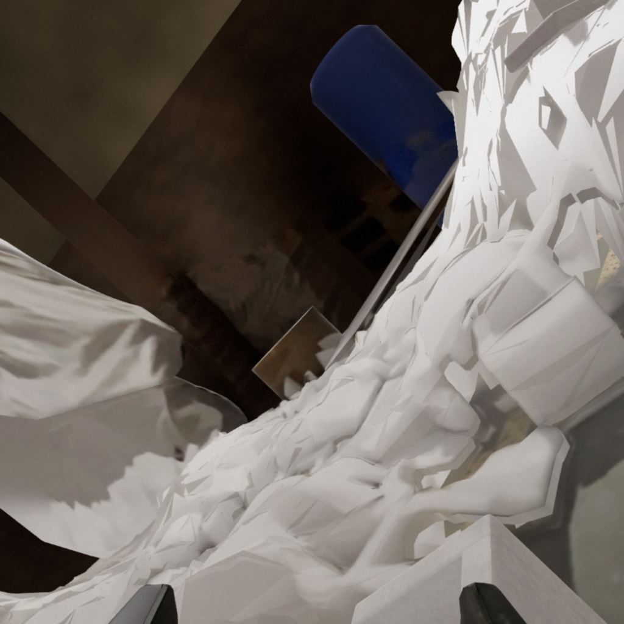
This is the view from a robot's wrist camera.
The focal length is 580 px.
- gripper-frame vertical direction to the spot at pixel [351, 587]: down
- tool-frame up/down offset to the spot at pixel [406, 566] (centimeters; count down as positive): +27
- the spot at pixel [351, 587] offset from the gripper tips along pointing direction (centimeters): 25
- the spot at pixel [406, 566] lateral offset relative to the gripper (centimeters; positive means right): +7
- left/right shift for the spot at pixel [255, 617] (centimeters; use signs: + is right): -5
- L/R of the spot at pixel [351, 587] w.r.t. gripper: right
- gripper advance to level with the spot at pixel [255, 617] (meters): 0.22
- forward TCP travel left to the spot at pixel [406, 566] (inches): 10
